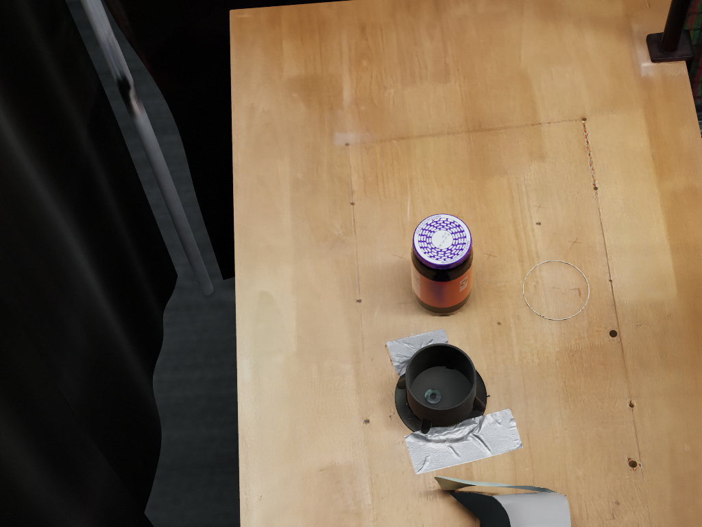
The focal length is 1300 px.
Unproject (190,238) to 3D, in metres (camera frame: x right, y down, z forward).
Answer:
(-0.289, -0.045, 2.336)

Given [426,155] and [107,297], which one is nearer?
[426,155]

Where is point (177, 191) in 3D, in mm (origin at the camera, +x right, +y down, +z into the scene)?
(-353, -147, 2652)

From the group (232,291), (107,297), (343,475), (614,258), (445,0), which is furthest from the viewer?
(232,291)

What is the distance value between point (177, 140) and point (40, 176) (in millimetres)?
949

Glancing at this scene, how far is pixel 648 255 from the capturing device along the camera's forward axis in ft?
5.16

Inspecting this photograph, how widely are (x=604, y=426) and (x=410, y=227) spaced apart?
1.113ft

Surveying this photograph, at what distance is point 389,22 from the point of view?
68.93 inches

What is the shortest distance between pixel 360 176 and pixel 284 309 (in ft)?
0.67

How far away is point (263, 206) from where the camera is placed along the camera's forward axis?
5.359ft

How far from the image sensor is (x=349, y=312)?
5.122 ft

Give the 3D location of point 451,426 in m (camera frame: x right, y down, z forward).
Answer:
(0.114, 0.185, 1.480)

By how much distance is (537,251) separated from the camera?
1.58 metres

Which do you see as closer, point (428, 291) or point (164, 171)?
point (428, 291)

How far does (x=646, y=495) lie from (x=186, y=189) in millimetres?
1441

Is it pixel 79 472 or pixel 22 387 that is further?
pixel 79 472

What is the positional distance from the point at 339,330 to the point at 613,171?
0.40 m

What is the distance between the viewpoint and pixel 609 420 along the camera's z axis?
1482mm

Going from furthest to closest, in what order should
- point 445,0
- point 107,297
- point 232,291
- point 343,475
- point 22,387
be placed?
point 232,291 → point 107,297 → point 445,0 → point 343,475 → point 22,387

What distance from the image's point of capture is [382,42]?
173.7 cm

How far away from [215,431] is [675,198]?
43.70 inches

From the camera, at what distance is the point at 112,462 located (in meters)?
2.10

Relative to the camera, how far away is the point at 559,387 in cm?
150.4
